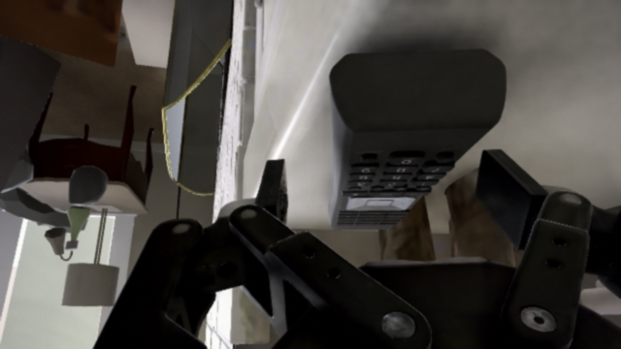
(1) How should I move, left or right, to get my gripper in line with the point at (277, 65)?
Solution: left
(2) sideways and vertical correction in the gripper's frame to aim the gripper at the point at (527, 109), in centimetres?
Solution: 6.4 right and 2.0 up
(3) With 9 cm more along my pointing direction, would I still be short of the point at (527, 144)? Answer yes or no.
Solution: No.
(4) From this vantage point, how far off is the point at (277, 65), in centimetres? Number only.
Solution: 22.6
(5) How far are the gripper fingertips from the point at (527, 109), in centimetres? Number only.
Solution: 6.8
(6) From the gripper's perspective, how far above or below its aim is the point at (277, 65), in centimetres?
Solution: 2.5 up
